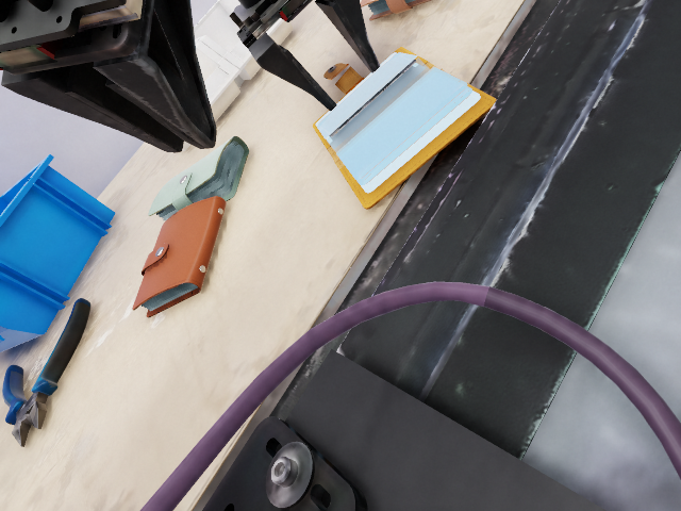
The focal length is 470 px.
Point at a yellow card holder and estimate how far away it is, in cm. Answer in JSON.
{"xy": [424, 132], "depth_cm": 30.2}
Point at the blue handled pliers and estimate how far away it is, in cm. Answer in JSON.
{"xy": [80, 313], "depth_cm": 48.9}
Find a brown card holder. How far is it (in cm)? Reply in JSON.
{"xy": [190, 232], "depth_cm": 42.0}
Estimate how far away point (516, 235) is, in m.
0.210
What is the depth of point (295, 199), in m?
0.374
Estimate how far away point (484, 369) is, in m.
0.182
